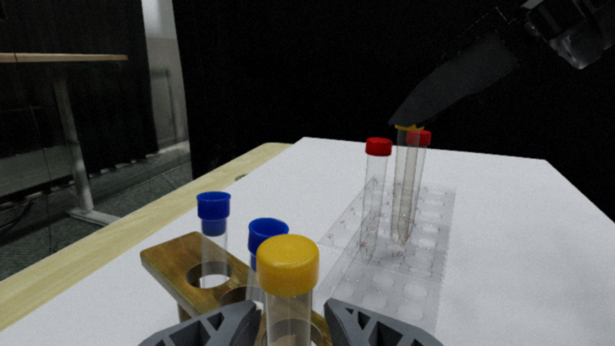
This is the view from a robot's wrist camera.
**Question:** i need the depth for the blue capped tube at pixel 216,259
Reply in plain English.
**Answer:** I'd say 163 millimetres.

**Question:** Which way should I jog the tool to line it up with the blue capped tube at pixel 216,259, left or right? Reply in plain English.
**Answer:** Left for the blue capped tube at pixel 216,259.

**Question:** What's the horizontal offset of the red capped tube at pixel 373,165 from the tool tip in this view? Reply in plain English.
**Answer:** Best guess: 62 millimetres right.

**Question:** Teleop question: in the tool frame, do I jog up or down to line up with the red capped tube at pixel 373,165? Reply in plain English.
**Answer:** It's up in the gripper's frame.

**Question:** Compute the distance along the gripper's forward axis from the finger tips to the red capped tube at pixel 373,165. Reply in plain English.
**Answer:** It's 150 millimetres.

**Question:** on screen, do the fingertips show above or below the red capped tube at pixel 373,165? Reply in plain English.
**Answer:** In the frame, the fingertips are below the red capped tube at pixel 373,165.

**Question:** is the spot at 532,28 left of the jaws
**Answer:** nope

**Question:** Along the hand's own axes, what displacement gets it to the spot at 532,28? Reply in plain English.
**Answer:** It's 101 millimetres right, 109 millimetres up and 28 millimetres forward.

